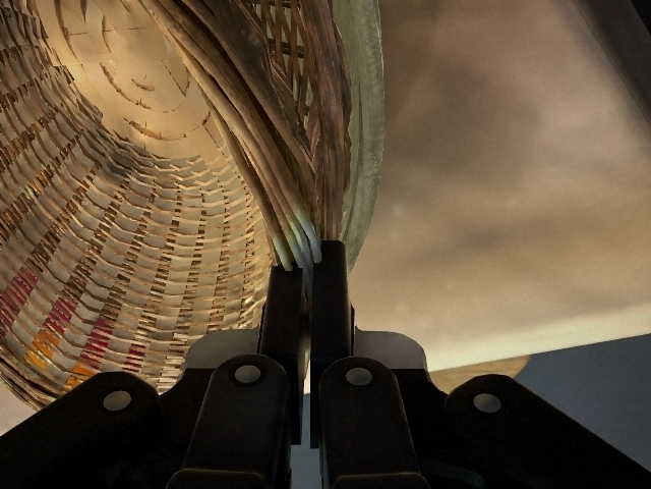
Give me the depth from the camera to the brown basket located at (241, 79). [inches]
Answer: 4.2
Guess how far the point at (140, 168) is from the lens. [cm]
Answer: 23.9
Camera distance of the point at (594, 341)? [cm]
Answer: 28.3
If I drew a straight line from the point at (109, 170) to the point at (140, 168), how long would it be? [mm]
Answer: 12
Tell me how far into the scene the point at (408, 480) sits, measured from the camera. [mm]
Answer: 84
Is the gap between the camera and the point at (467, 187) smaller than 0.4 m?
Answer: Yes
